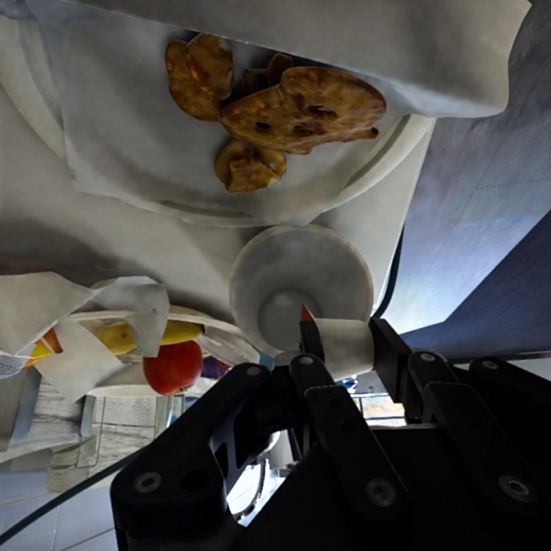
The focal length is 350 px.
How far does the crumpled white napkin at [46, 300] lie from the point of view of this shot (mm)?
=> 209
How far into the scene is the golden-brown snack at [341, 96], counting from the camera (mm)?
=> 102
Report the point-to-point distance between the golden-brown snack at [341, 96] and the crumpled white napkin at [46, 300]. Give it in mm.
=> 201
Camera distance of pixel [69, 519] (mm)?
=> 693
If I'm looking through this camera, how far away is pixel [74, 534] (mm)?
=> 701
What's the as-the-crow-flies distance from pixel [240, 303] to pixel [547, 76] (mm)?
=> 1408
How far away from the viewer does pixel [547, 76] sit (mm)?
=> 1106
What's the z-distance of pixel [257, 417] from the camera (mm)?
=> 112
